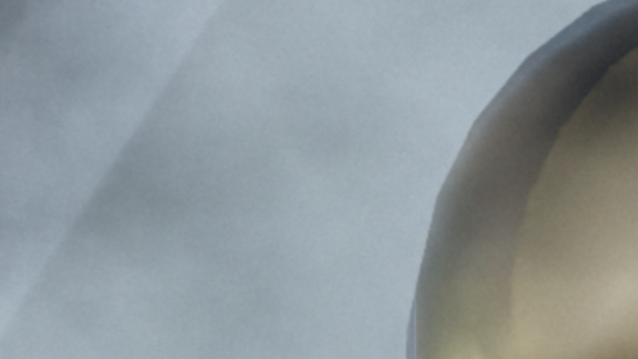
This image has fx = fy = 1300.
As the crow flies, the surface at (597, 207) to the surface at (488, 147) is 3.4cm.
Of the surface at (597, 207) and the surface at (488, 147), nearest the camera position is the surface at (597, 207).
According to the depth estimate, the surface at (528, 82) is 22.4cm from the camera.
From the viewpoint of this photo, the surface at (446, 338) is 21.5cm away.
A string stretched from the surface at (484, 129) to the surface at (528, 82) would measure 1.1cm.
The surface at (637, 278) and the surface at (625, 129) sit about 2.4cm from each other.
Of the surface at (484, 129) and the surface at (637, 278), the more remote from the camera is the surface at (484, 129).
